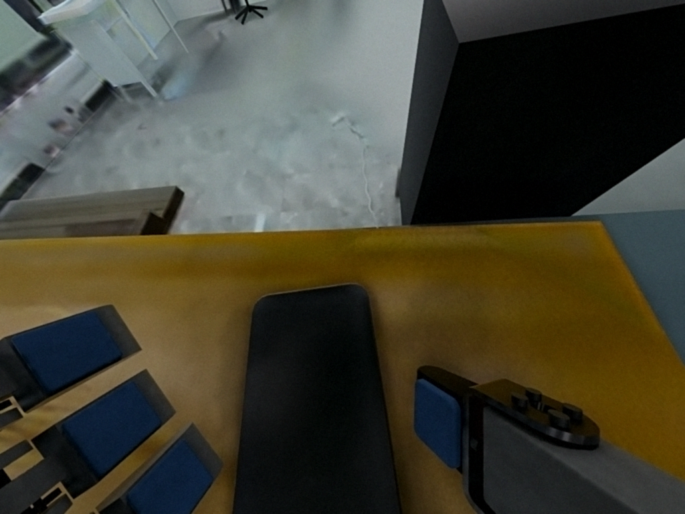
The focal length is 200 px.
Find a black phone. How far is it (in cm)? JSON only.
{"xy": [324, 455], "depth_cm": 9.2}
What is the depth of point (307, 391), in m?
0.10
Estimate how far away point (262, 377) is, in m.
0.11
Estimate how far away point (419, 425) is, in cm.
7.8
